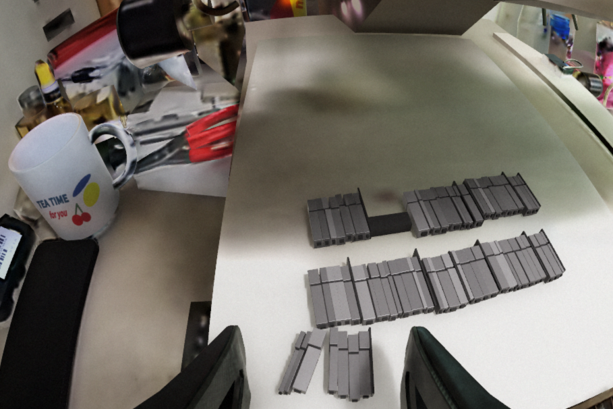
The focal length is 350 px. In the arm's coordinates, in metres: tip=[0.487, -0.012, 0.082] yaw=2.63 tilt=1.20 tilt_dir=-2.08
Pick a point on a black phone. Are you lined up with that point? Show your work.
Black phone: at (41, 376)
Where the gripper would land if lowered vertically: (324, 370)
Offset right in the picture ~ -0.215 m
Offset up in the picture ~ -0.008 m
Picture right, in the arm's axes = (cos(yaw), sin(yaw)) = (cos(2.63), sin(2.63)) = (-0.872, 0.490)
Picture up, in the arm's axes = (-sin(yaw), cos(yaw)) = (-0.490, -0.872)
Move = offset right * picture right + offset up * picture up = -0.215 * (-0.872, 0.490) + (-0.008) * (-0.490, -0.872) = (0.191, -0.098) m
New position = tip + move = (0.487, -0.012) + (0.191, -0.098) = (0.678, -0.110) m
Distance to move = sqrt(0.191**2 + (-0.098)**2) = 0.215 m
Lined up (within 0.02 m)? 0.215 >= 0.02, so no
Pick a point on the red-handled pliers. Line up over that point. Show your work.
Red-handled pliers: at (187, 145)
Where the gripper would land if lowered vertically: (324, 370)
Offset right in the picture ~ -0.150 m
Offset up in the picture ~ 0.252 m
Picture right, in the arm's axes = (cos(yaw), sin(yaw)) = (cos(2.63), sin(2.63)) = (-0.872, 0.490)
Picture up, in the arm's axes = (-sin(yaw), cos(yaw)) = (-0.490, -0.872)
Move = offset right * picture right + offset up * picture up = -0.150 * (-0.872, 0.490) + 0.252 * (-0.490, -0.872) = (0.007, -0.293) m
New position = tip + move = (0.487, -0.012) + (0.007, -0.293) = (0.494, -0.305) m
Distance to move = sqrt(0.007**2 + (-0.293)**2) = 0.293 m
Lined up to begin with (within 0.02 m)? 0.293 >= 0.02, so no
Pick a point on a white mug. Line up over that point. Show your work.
White mug: at (75, 165)
Where the gripper would land if lowered vertically: (324, 370)
Offset right in the picture ~ -0.207 m
Offset up in the picture ~ 0.150 m
Picture right, in the arm's axes = (cos(yaw), sin(yaw)) = (cos(2.63), sin(2.63)) = (-0.872, 0.490)
Picture up, in the arm's axes = (-sin(yaw), cos(yaw)) = (-0.490, -0.872)
Move = offset right * picture right + offset up * picture up = -0.207 * (-0.872, 0.490) + 0.150 * (-0.490, -0.872) = (0.107, -0.232) m
New position = tip + move = (0.487, -0.012) + (0.107, -0.232) = (0.594, -0.244) m
Distance to move = sqrt(0.107**2 + (-0.232)**2) = 0.255 m
Lined up to begin with (within 0.02 m)? 0.255 >= 0.02, so no
